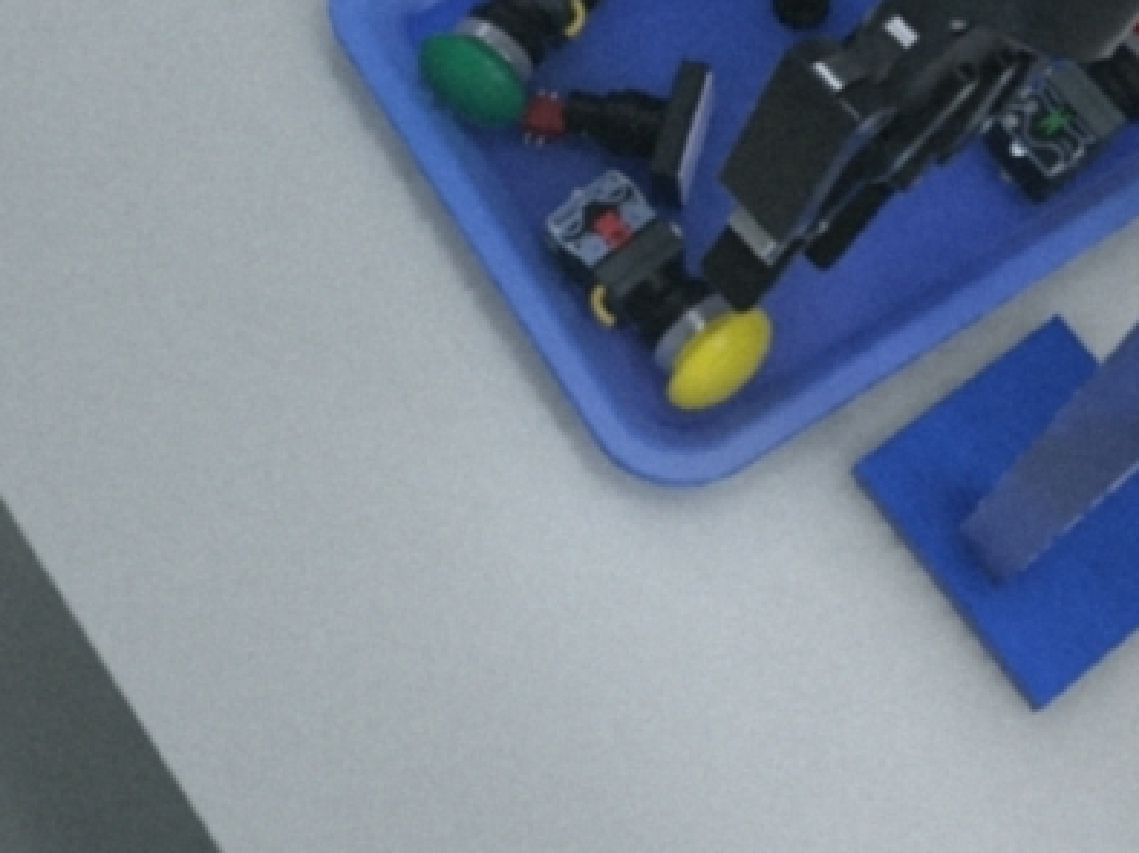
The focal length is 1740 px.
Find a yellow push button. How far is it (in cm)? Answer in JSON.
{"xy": [687, 321], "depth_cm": 55.3}
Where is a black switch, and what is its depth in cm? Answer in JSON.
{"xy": [658, 136], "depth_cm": 58.5}
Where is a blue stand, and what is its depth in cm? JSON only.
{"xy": [1036, 517], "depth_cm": 48.8}
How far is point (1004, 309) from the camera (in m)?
0.608
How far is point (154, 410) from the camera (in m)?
0.561
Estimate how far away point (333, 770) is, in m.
0.524
